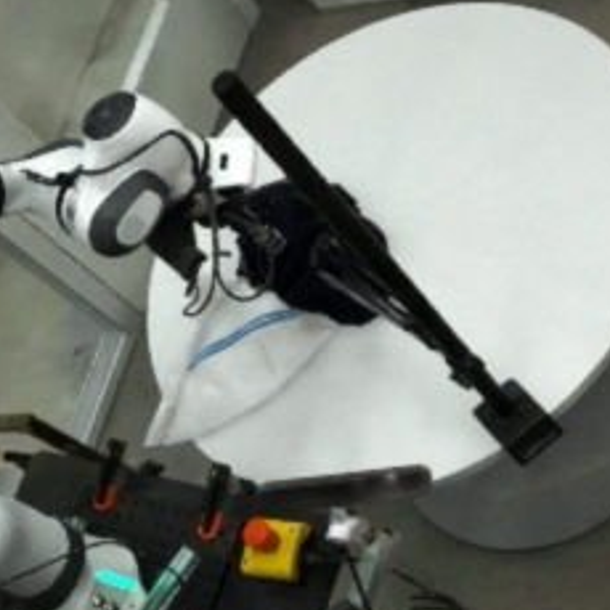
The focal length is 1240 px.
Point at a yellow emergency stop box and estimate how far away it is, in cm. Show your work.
Position in the image: (287, 566)
Opposite edges: (282, 583), (288, 522)
Size in pixels = √((288 - 282)² + (583 - 522)²) = 61 px
Real size ≈ 7.9 cm
Depth = focal length × real size / size in pixels = 1240 × 7.9 / 61 = 160.6 cm
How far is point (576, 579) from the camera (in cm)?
233.5
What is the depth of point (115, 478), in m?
1.88
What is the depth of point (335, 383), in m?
1.92
